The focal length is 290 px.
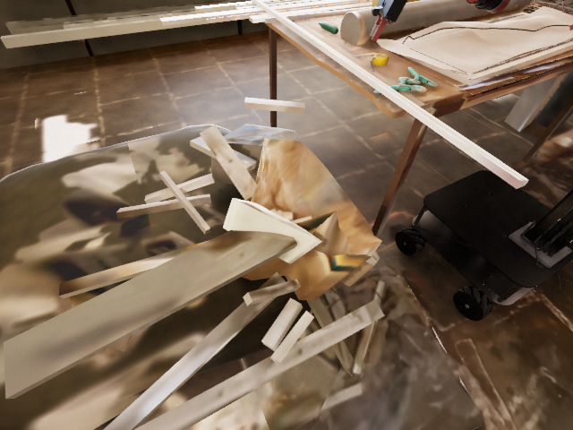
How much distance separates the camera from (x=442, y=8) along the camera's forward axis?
1334mm

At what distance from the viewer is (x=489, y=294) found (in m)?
1.345

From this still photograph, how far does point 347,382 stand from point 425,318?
0.494m

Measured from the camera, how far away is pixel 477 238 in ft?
4.390

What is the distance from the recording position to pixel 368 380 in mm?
1200

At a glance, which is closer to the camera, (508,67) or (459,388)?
(508,67)

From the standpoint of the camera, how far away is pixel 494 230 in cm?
137.2

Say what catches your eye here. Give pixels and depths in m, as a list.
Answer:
- white angular scrap (273, 222): 0.896 m
- long white profile (354, 68): 1.010 m

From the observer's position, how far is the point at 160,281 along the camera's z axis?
840 millimetres

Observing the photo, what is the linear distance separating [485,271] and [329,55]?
1.233m

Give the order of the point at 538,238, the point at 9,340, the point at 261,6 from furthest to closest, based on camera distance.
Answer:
1. the point at 261,6
2. the point at 538,238
3. the point at 9,340

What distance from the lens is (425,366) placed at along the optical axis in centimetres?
124.6

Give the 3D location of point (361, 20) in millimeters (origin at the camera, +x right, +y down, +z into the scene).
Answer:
(298, -776, 1167)

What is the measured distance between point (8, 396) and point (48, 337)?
5.48 inches

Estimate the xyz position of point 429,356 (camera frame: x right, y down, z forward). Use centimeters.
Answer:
(62.1, 61.7, 127.3)

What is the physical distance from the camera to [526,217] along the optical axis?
1.434 metres

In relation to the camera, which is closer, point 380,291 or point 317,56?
point 317,56

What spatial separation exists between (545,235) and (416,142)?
76.6 centimetres
